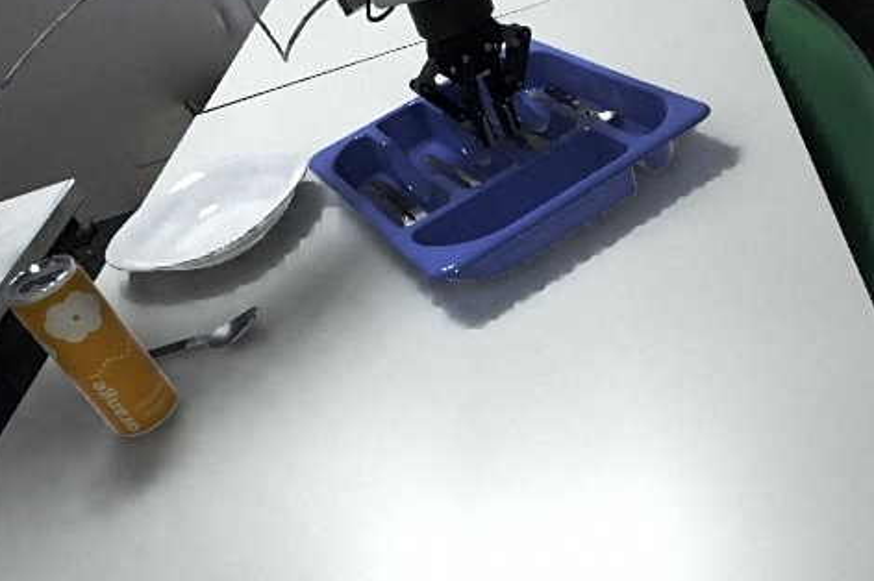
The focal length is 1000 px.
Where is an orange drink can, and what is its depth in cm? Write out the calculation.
Position in the image: (100, 345)
Opposite edges: (29, 268), (160, 423)
Apparent size = √((160 - 29)² + (423 - 268)²) = 203 px
Physical size ≈ 15.5 cm
Distance = focal length × physical size / apparent size = 1000 × 15.5 / 203 = 76.4 cm
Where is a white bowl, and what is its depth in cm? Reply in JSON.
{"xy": [200, 204], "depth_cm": 111.1}
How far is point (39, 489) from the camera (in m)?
0.806
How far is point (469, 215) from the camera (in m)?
0.864
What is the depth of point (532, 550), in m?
0.594
